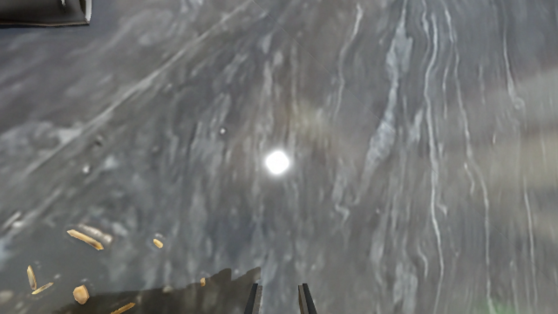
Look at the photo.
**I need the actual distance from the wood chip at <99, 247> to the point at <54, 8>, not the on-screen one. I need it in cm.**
~24.0 cm

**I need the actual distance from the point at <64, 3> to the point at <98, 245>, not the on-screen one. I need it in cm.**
~24.1 cm

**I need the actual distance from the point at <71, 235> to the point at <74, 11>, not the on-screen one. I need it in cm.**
~22.4 cm

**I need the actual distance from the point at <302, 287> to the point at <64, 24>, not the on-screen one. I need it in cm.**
~34.8 cm

